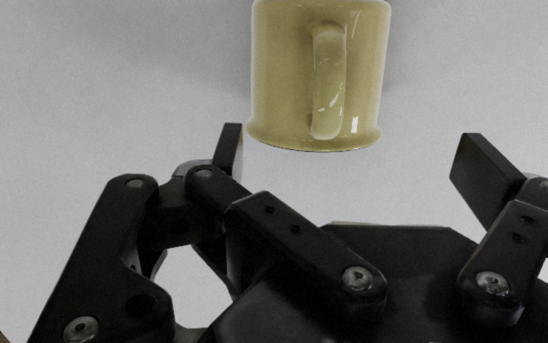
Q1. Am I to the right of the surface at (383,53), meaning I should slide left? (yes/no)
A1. No

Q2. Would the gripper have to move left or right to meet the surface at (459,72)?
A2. Right

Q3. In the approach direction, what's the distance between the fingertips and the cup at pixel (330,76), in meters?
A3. 0.03 m

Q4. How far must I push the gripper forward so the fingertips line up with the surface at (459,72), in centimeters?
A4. 15 cm

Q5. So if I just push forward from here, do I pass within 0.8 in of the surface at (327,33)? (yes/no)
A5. No

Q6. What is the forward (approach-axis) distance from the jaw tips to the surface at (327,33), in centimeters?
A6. 5 cm

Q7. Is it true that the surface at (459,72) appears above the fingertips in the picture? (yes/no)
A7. Yes

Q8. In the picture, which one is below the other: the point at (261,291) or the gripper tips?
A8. The point at (261,291)

